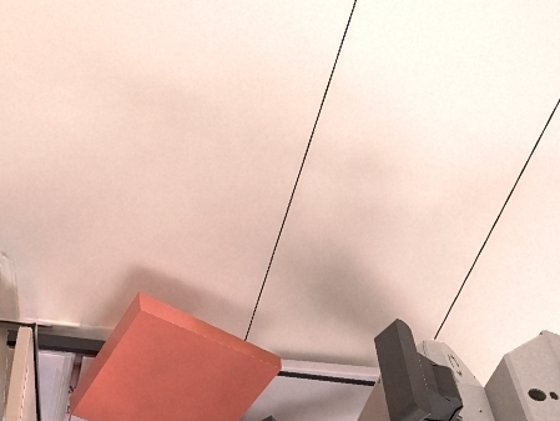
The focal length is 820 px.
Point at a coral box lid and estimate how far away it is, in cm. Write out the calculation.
Pixel: (171, 401)
Endpoints: (100, 350), (241, 416)
Span in pixels = √((241 - 100)² + (416 - 350)²) = 156 px
Actual span ≈ 32.9 cm
Depth = focal length · actual span / span in pixels = 820 · 32.9 / 156 = 172.9 cm
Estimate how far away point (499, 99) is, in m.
1.478
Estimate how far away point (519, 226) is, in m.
1.670
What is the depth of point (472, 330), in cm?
185.1
